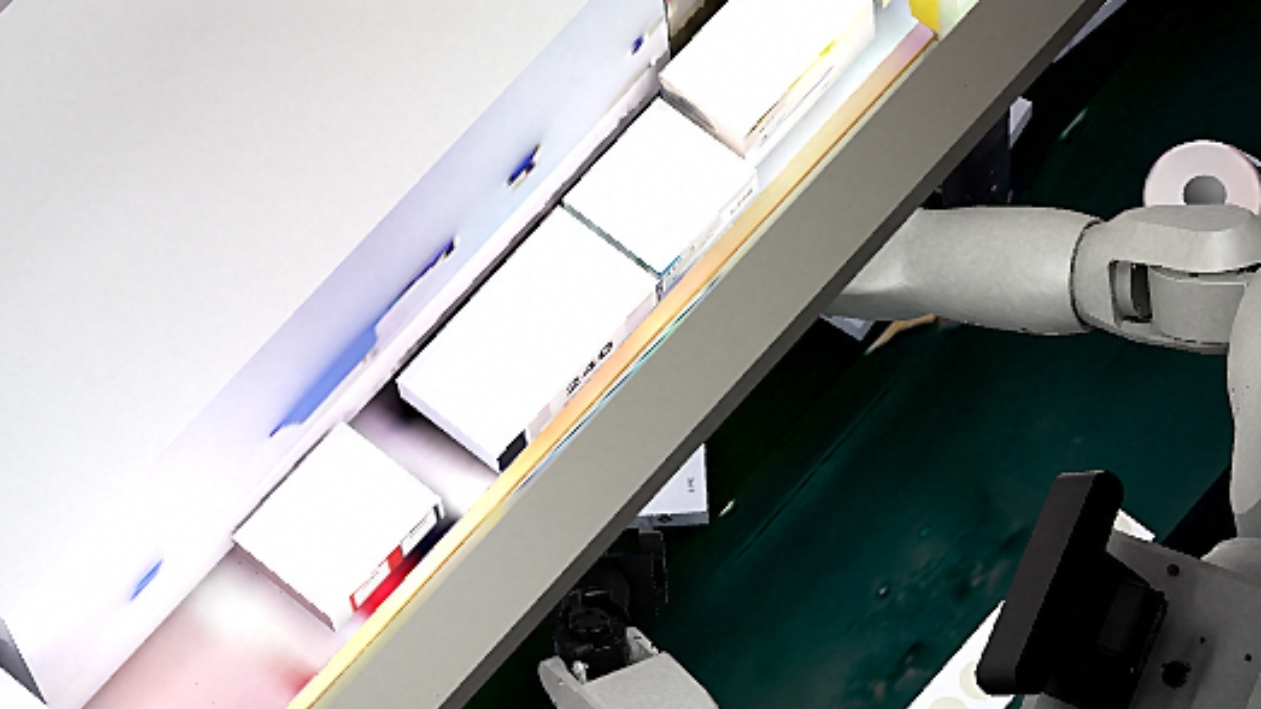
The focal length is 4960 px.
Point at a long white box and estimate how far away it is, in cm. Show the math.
Position in the image: (570, 266)
Opposite edges: (444, 431), (613, 248)
Span in the image = √((613 − 444)² + (431 − 248)²) = 249 px
Actual span ≈ 20.2 cm
Depth = focal length × actual span / span in the image = 4960 × 20.2 / 249 = 402.4 cm
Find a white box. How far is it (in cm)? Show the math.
Position in the image: (779, 71)
Opposite edges: (721, 7), (819, 98)
Span in the image = √((819 − 721)² + (98 − 7)²) = 134 px
Actual span ≈ 11.3 cm
Depth = focal length × actual span / span in the image = 4960 × 11.3 / 134 = 418.3 cm
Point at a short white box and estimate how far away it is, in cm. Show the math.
Position in the image: (652, 215)
Opposite edges: (612, 145), (713, 238)
Span in the image = √((713 − 612)² + (238 − 145)²) = 137 px
Actual span ≈ 11.2 cm
Depth = focal length × actual span / span in the image = 4960 × 11.2 / 137 = 405.5 cm
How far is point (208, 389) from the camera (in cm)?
373.6
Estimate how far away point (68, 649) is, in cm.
381.9
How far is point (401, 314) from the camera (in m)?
3.928
